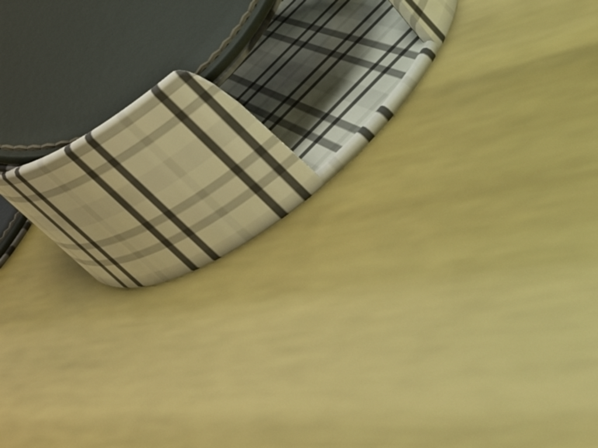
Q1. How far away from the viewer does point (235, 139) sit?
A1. 26.8 cm

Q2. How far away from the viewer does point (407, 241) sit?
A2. 23.6 cm

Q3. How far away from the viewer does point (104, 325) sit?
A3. 29.5 cm

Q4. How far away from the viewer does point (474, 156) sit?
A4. 24.2 cm

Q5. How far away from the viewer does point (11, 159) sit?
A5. 28.5 cm

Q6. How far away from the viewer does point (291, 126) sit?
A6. 30.0 cm

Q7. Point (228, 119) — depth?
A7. 26.6 cm

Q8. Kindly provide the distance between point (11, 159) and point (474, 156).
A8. 10.2 cm

